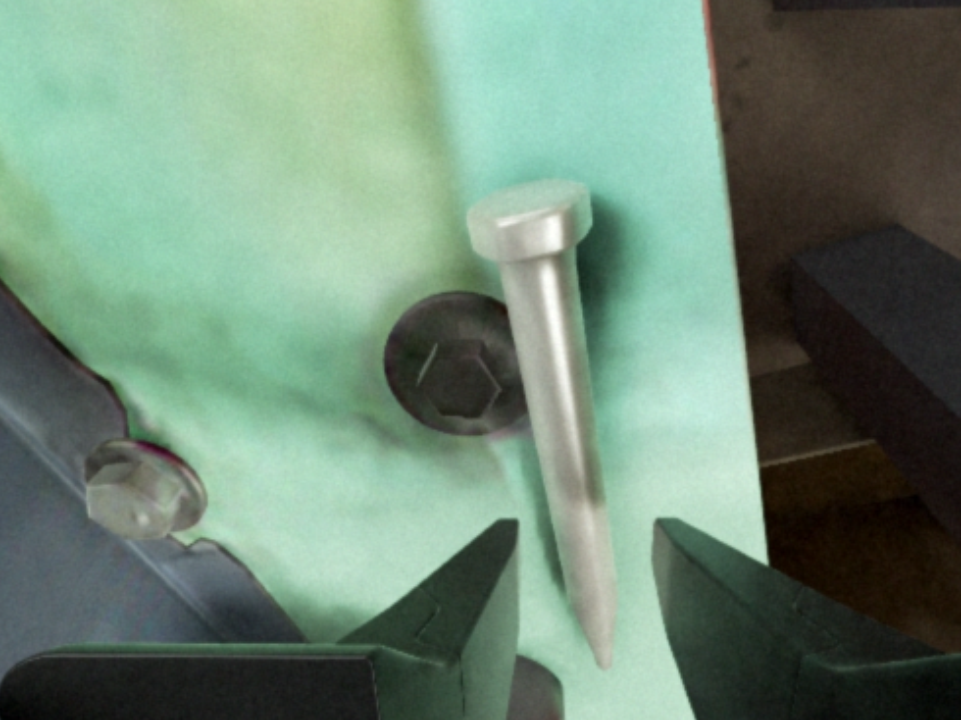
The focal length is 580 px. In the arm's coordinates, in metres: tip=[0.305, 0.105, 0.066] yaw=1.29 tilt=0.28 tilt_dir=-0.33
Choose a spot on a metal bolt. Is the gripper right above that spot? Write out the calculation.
Metal bolt: pixel (142, 479)
Spot straight below the gripper: (582, 516)
Error right in the image ≈ -0.096 m
Error up in the image ≈ 0.007 m
Image right, in the arm's axes = (cos(yaw), sin(yaw)) = (cos(1.29), sin(1.29)) = (0.277, 0.961)
Image up, in the arm's axes = (-sin(yaw), cos(yaw)) = (-0.961, 0.277)
Move = error right × image right + error up × image up = -0.096 × (0.277, 0.961) + 0.007 × (-0.961, 0.277) = (-0.033, -0.090) m
Goal = tip + move = (0.305, 0.105) + (-0.033, -0.090) = (0.272, 0.015) m
Length of the move = √((-0.033)² + (-0.090)²) = 0.096 m
Lined up (within 0.02 m)? 0.096 ≥ 0.02, so no
